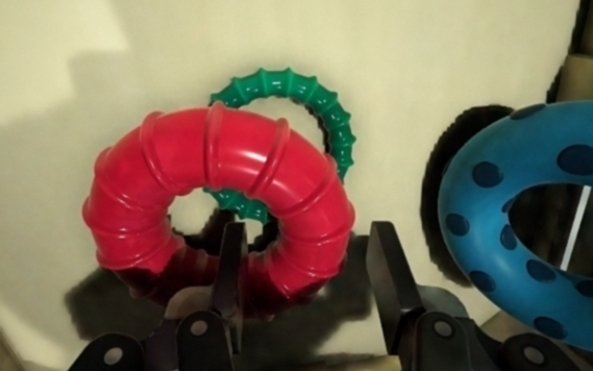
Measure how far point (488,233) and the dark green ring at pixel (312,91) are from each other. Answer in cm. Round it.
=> Looks like 9 centimeters.
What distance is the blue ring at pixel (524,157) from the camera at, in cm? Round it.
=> The blue ring at pixel (524,157) sits about 12 centimeters away.
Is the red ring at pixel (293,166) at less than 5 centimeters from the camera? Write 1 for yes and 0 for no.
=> 0
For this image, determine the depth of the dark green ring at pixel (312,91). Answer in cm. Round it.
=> About 13 centimeters from the camera.
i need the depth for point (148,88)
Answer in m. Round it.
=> Approximately 0.13 meters.
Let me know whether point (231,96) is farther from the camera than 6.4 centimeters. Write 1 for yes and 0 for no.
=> 1
